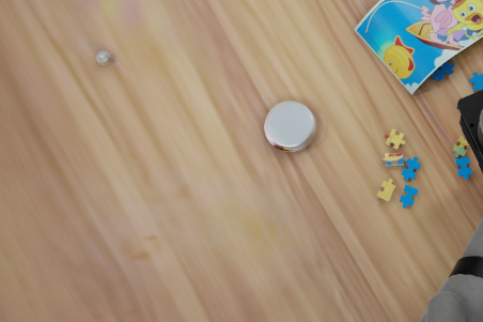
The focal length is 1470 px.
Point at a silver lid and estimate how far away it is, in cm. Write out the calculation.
Location: (283, 131)
Edge pixels: (272, 108), (308, 144)
Size in pixels = sqrt((308 - 272)^2 + (144 - 108)^2) = 51 px
Real size ≈ 5.7 cm
Depth = focal length * real size / size in pixels = 1470 * 5.7 / 51 = 164.3 cm
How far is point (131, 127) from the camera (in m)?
1.648
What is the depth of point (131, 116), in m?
1.652
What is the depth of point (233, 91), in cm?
165.3
